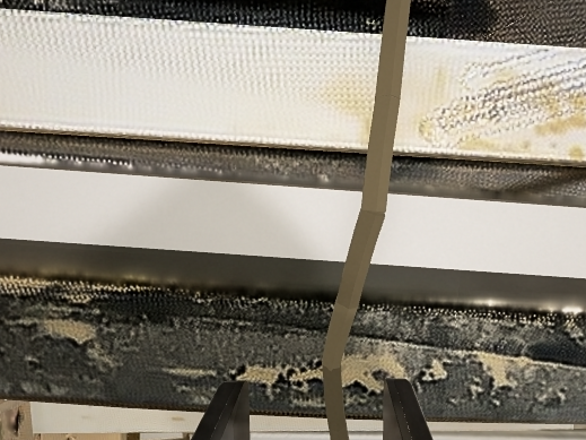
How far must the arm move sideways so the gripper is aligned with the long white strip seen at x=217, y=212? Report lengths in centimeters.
Left by 4.3 cm.

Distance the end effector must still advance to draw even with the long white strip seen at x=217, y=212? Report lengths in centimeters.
4.6 cm.

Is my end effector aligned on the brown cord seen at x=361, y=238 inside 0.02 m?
No.

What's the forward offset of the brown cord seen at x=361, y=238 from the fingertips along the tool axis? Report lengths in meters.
0.028 m.

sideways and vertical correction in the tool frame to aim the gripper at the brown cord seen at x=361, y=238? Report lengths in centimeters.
Right by 1.5 cm; up by 3.8 cm.

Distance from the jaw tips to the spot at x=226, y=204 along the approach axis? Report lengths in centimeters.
4.6 cm.

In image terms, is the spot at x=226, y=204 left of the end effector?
Yes.

